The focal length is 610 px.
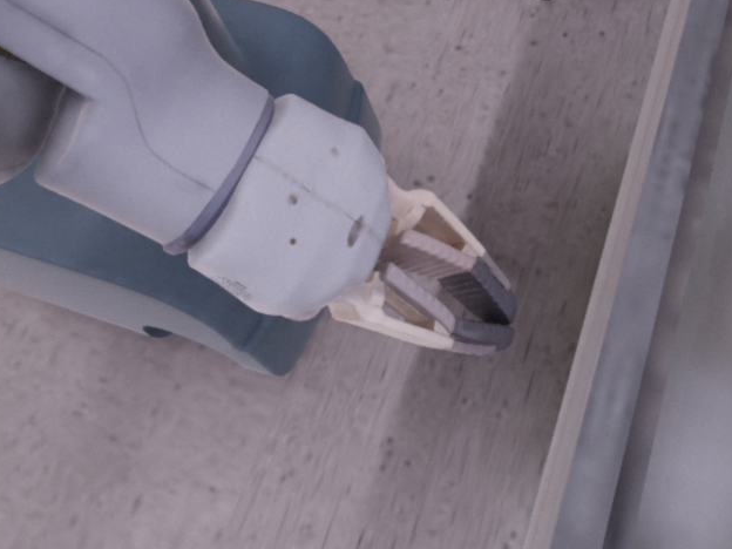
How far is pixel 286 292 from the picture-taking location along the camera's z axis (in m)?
0.252

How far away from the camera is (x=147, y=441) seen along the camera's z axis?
82.6 cm

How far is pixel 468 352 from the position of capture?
30.5 centimetres

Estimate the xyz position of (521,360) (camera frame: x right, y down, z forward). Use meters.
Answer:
(0.199, 0.110, 0.776)

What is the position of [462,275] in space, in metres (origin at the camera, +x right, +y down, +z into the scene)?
(0.050, 0.000, 0.312)

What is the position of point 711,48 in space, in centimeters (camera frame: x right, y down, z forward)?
(17.8, -11.6, 30.8)

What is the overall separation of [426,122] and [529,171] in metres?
0.175

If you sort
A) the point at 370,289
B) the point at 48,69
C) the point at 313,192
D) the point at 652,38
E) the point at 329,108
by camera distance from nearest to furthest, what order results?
the point at 48,69, the point at 313,192, the point at 370,289, the point at 329,108, the point at 652,38

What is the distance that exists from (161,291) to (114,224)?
0.082m

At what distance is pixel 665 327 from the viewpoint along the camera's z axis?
281 millimetres

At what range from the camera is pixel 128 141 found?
0.223 m

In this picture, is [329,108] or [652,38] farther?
[652,38]

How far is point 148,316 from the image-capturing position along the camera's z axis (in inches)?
26.70

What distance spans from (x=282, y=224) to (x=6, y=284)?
736 millimetres

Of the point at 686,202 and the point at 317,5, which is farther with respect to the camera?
the point at 317,5

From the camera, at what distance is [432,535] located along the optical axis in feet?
2.370

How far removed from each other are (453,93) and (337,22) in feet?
0.806

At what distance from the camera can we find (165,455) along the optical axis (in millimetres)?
815

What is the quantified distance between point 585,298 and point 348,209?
61.0 cm

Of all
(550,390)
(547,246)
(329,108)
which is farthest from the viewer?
(547,246)

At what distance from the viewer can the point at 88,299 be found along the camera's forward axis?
717 millimetres

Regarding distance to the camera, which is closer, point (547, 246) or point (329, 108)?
point (329, 108)

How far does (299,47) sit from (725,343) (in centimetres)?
51.1
